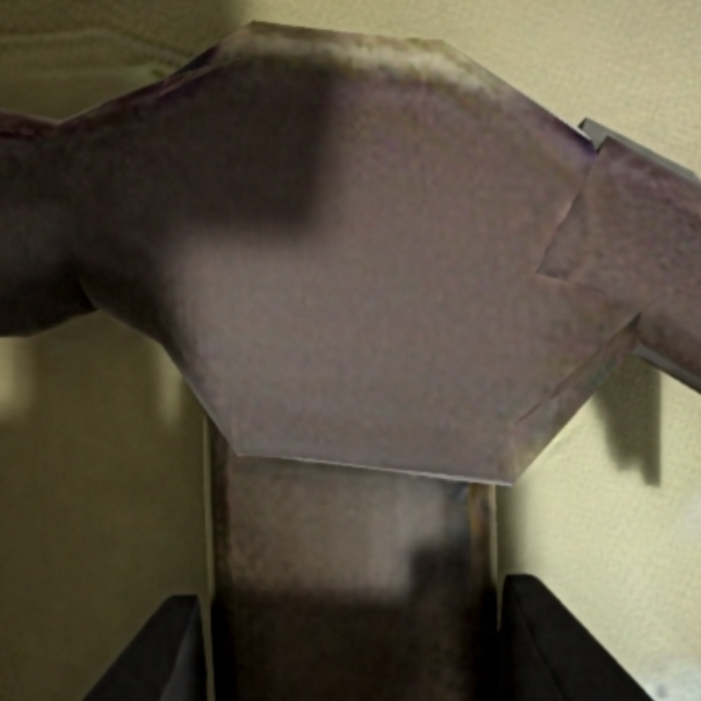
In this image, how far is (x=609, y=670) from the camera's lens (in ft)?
0.271

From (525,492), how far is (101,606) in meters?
0.063

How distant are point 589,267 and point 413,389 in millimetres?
18

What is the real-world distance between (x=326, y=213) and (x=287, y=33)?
1.8 cm

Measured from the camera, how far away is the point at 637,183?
0.092m

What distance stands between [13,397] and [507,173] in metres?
0.089

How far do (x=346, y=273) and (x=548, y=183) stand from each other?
1.9 cm

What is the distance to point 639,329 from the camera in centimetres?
9.3

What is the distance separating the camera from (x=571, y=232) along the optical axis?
92 mm

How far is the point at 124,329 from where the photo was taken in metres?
0.154

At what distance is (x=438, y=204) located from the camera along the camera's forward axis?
0.094 metres

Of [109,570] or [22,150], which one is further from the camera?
[109,570]

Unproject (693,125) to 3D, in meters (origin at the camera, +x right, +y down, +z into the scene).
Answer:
(0.050, -0.033, 0.157)

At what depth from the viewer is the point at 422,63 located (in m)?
0.096

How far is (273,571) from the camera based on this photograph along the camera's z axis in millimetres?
100

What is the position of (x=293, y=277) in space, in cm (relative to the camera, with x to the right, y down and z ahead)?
(-0.5, -0.6, 9.5)

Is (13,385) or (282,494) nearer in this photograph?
(282,494)

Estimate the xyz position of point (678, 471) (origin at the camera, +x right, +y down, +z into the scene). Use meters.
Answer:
(0.048, 0.018, 0.155)

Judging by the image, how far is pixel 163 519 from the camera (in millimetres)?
153

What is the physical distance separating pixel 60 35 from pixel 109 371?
0.160 feet

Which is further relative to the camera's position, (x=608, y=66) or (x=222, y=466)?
(x=608, y=66)
